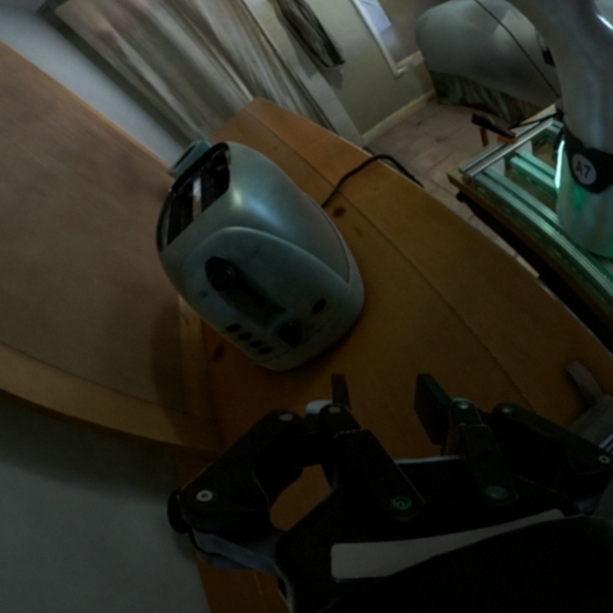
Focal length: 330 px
Check whether the distance from the camera to the point at 489,172 exceeds 1000 millimeters. Write 1 for yes and 0 for no. 0
Tell me how far into the scene the toaster at 308,276 sits, measured from the camera. Measure in millimeters. About 280 millimeters.
depth of the point at 591,95
Measure in millimeters. About 156 millimeters.
How much further away from here is the point at 479,36 than the point at 68,98, in millimeters? About 489 millimeters.
